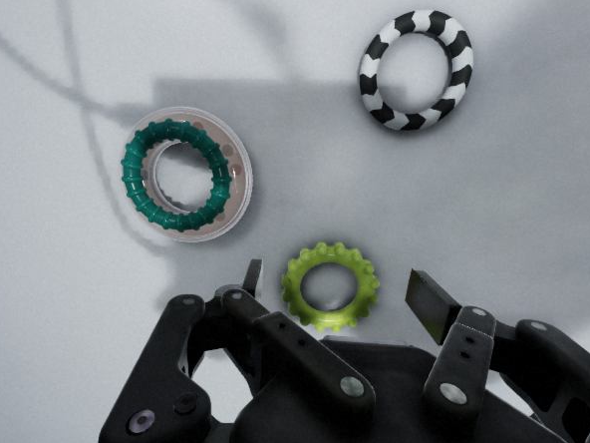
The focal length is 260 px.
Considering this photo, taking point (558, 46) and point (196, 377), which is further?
point (196, 377)

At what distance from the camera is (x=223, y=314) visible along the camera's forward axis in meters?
0.105

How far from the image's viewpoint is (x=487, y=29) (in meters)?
0.155

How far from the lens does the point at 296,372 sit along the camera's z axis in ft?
0.246

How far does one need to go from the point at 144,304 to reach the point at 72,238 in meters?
0.073

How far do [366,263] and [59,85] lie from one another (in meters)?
0.231

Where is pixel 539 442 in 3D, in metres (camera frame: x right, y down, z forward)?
(0.058, 0.053, 0.068)

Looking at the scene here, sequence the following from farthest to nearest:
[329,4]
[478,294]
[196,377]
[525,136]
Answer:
1. [196,377]
2. [478,294]
3. [525,136]
4. [329,4]

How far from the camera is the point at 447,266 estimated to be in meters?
0.193

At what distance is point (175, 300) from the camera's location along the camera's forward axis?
10.2cm

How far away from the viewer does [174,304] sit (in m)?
0.099

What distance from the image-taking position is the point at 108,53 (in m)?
0.153

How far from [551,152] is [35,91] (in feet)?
1.070

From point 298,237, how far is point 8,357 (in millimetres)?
281

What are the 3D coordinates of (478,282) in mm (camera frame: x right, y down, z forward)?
(128, 44, 197)

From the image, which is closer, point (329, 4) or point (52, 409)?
point (329, 4)

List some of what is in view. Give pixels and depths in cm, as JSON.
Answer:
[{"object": "dark green ring", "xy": [181, 132], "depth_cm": 13.4}]

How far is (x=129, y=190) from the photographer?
144 mm
